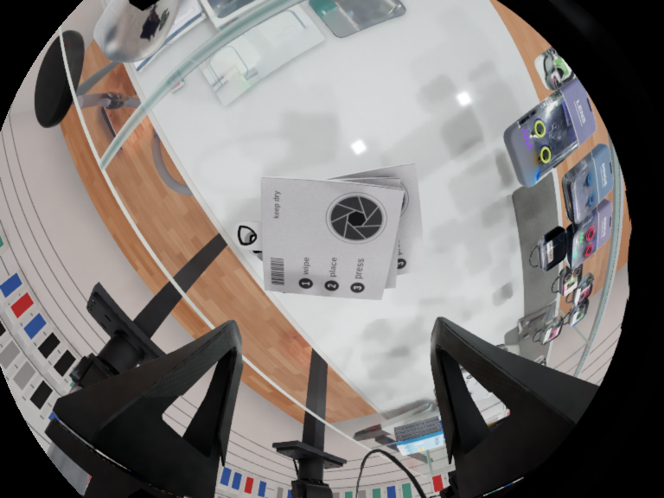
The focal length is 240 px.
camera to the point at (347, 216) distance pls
160 mm, roughly.
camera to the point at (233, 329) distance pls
93 mm, roughly.
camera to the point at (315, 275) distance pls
180 mm, roughly.
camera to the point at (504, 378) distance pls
46 mm, roughly.
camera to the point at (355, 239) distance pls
167 mm, roughly.
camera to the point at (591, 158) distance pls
145 mm, roughly.
